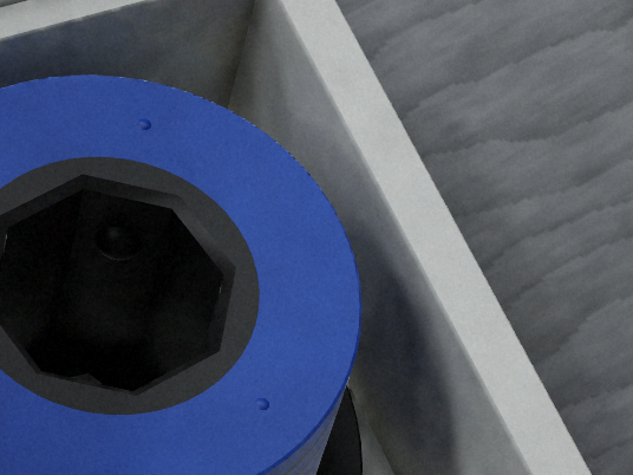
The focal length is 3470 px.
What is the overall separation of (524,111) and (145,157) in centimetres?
7.2

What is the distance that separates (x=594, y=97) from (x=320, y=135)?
5.3 cm

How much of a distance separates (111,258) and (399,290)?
3.0cm

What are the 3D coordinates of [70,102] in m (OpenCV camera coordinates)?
(-0.024, -0.013, 0.340)

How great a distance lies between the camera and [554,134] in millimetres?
397

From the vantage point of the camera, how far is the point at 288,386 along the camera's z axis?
1.072ft

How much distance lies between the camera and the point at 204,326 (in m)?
0.34

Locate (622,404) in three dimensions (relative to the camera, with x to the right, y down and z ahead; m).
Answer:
(0.033, 0.018, 0.378)

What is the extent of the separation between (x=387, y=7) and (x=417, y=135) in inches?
0.71

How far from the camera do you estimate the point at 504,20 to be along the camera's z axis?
0.41 meters

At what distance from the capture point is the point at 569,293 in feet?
1.26

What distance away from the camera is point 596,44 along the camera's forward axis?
0.41 meters

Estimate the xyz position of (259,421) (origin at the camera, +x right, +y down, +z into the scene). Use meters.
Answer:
(-0.005, 0.017, 0.324)

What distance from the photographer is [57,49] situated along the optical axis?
0.36 meters

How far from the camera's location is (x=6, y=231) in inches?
13.07

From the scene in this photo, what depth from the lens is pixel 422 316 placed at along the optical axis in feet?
1.14
